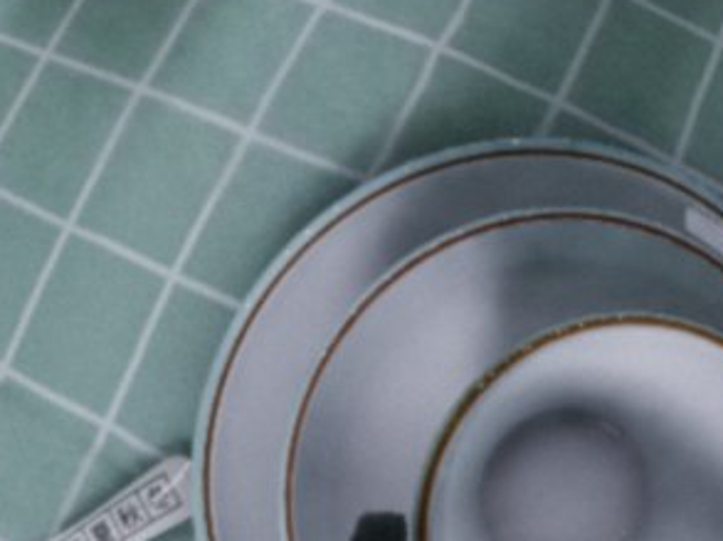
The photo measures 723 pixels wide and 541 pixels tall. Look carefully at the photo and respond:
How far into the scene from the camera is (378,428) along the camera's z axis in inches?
7.09

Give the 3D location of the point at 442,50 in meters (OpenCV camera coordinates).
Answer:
(0.024, -0.066, 0.222)

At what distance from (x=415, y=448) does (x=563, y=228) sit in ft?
0.214

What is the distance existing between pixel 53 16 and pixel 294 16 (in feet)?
0.270

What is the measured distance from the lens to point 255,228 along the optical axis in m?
0.215

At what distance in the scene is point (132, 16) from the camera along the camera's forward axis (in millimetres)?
230

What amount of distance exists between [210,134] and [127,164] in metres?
0.027

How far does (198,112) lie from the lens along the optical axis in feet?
0.730

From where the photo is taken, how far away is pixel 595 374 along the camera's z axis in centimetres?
15.8

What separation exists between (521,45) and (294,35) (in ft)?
0.224

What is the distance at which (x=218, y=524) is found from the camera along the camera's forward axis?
18.2cm

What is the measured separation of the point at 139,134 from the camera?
223 millimetres

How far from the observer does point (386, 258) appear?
200 mm

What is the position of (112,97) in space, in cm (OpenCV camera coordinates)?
(-7.7, -5.5, 22.5)

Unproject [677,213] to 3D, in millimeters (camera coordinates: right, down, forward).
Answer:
(85, -17, 193)

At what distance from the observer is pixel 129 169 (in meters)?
0.221
